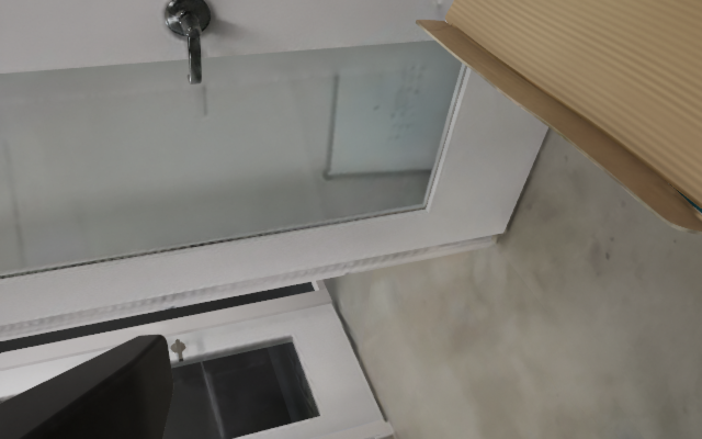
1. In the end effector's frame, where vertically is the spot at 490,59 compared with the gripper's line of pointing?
2.9 cm up
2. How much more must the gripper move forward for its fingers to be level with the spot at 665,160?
16.5 cm
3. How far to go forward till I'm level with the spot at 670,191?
15.2 cm
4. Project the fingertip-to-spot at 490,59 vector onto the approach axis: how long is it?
27.7 cm
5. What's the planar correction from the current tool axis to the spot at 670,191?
10.9 cm right; 1.3 cm down
